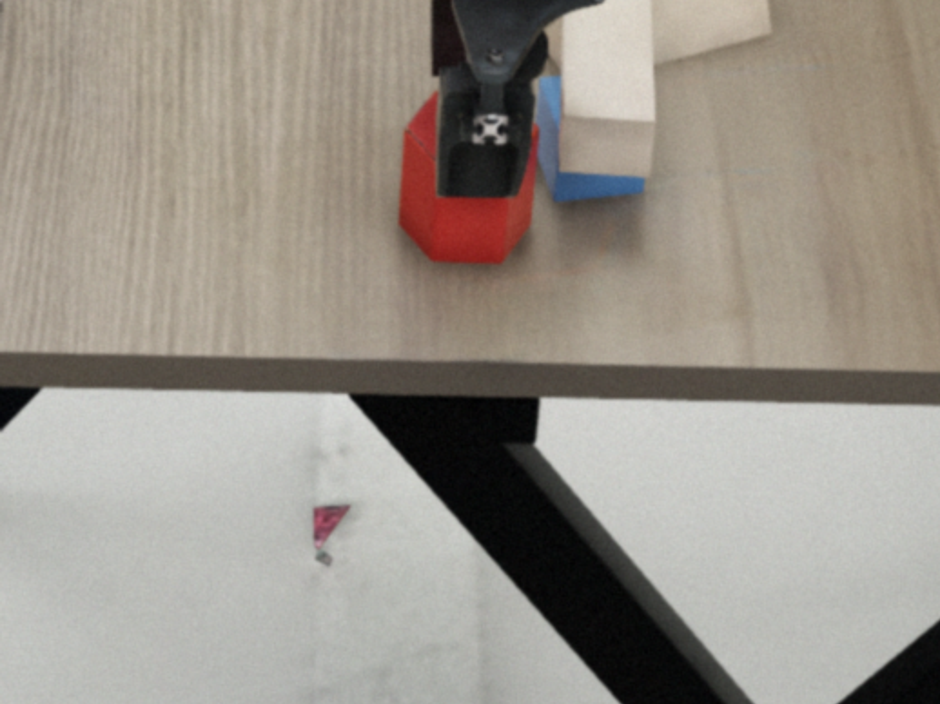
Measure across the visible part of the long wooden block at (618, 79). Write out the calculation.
Actual size: about 2.9 cm
Endpoints: (561, 79), (652, 79)
Apparent size = 652 - 561 = 91 px
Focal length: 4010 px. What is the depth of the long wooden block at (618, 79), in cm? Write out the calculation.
Distance from the camera = focal length * actual size / apparent size = 4010 * 2.9 / 91 = 127.8 cm
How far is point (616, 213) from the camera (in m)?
1.282
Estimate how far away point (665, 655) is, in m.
1.319
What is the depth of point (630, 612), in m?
1.304
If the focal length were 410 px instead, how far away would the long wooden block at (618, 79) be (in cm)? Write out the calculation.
Distance from the camera = focal length * actual size / apparent size = 410 * 2.9 / 91 = 13.1 cm
